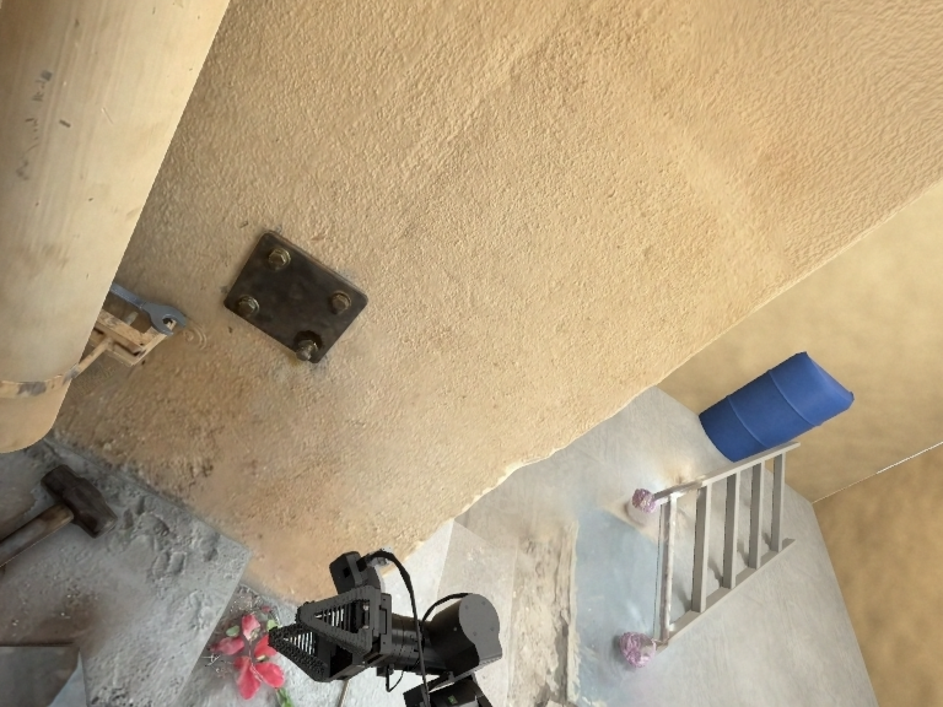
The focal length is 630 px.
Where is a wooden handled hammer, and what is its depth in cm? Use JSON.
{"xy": [69, 489], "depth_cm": 81.6}
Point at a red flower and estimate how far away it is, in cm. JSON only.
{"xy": [263, 651], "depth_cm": 97.6}
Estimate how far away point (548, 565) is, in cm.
212.4
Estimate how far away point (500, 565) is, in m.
1.676
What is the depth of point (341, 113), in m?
0.518
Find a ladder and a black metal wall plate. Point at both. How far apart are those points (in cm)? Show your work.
Ladder: at (644, 501), depth ≈ 206.9 cm
Black metal wall plate: at (281, 308), depth ≈ 64.4 cm
Offset in the image plane ≈ 93.0 cm
Depth offset = 206.9 - 64.4 = 142.5 cm
Total distance = √(offset in the image plane² + depth offset²) = √(93.0² + 142.5²) = 170.2 cm
